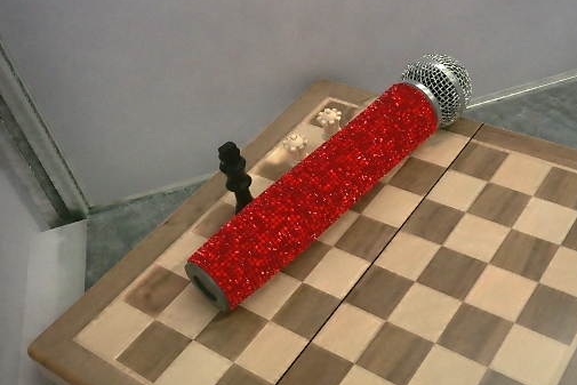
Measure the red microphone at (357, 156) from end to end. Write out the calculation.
True span ~ 22.3 cm
Endpoints: (200, 293), (462, 66)
Span in pixels = sqrt((462 - 200)**2 + (293 - 66)**2) = 347 px
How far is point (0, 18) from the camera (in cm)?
45.5
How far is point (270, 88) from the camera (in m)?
0.55
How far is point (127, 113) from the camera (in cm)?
52.6
